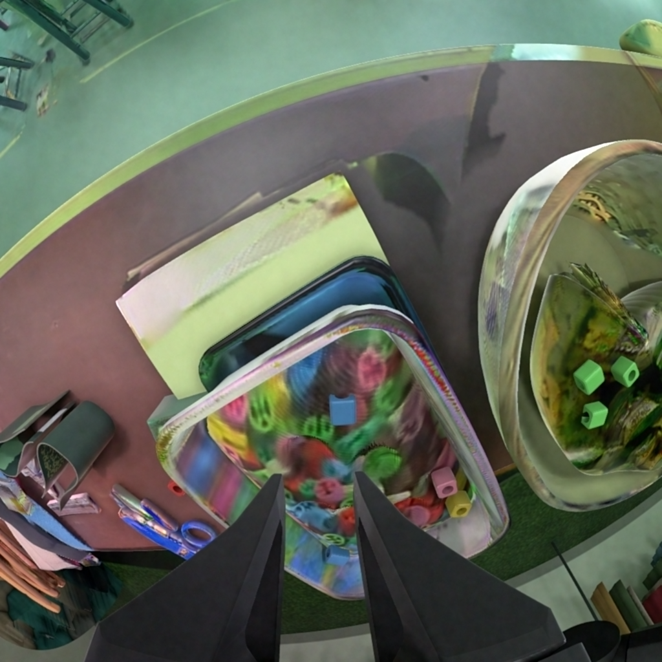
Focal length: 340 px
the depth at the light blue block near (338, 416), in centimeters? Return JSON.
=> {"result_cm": 13.9}
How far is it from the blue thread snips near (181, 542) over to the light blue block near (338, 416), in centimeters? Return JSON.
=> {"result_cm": 22.5}
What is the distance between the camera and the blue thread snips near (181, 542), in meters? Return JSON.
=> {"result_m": 0.240}
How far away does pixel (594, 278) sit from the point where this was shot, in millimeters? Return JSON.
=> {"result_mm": 140}
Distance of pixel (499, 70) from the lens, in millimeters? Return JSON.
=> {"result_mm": 145}
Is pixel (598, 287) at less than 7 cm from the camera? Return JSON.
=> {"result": false}
